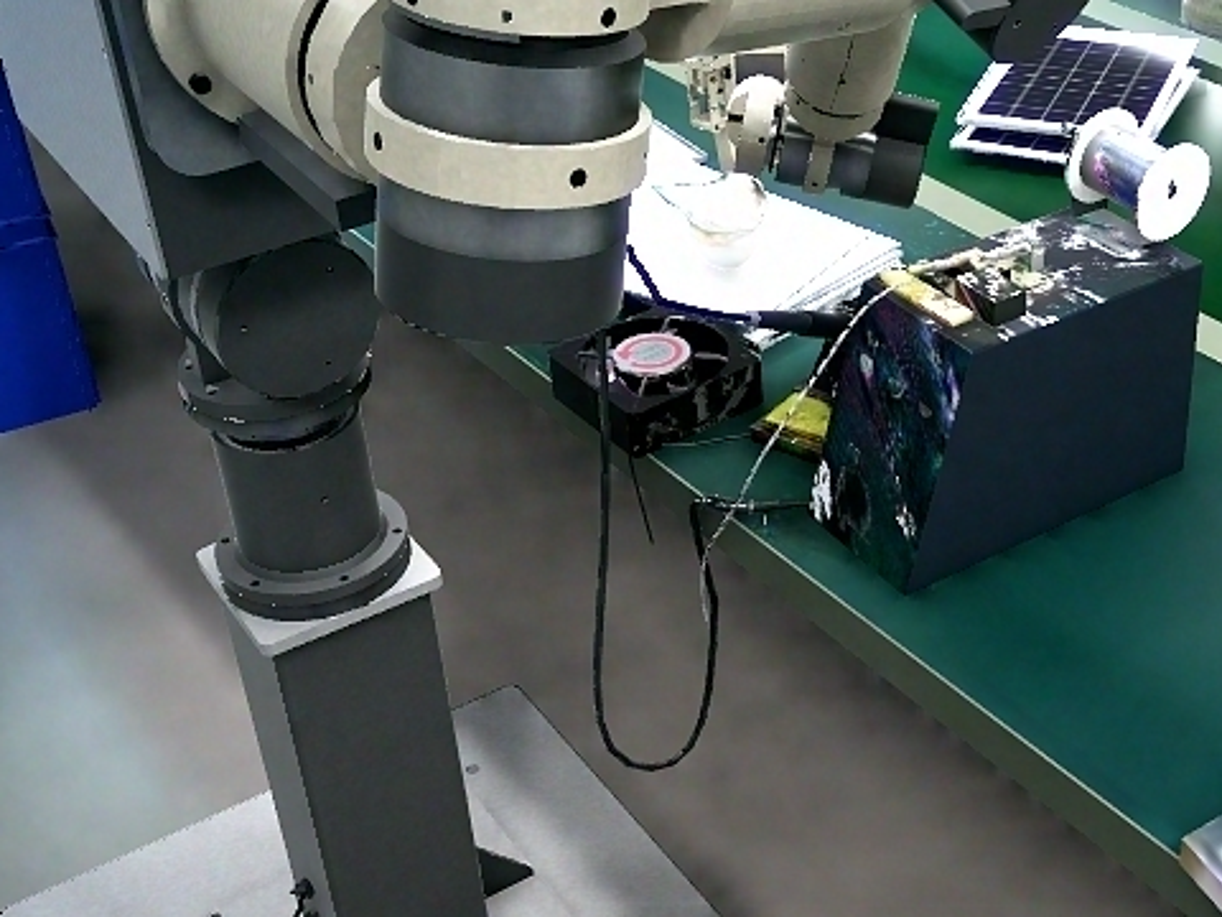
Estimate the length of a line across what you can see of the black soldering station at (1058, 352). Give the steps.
Actual size ≈ 29.7 cm
Edge pixels: (845, 546), (1175, 247)
Size in the image = sqrt((1175 - 845)^2 + (546 - 247)^2) = 445 px
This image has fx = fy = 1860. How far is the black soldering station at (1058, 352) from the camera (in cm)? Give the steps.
Depth = focal length * actual size / size in the image = 1860 * 29.7 / 445 = 124.1 cm
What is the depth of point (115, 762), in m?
2.21
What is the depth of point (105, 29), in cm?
94.6
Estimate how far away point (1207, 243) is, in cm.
165.4
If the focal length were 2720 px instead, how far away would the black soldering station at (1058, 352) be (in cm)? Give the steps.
Depth = focal length * actual size / size in the image = 2720 * 29.7 / 445 = 181.5 cm
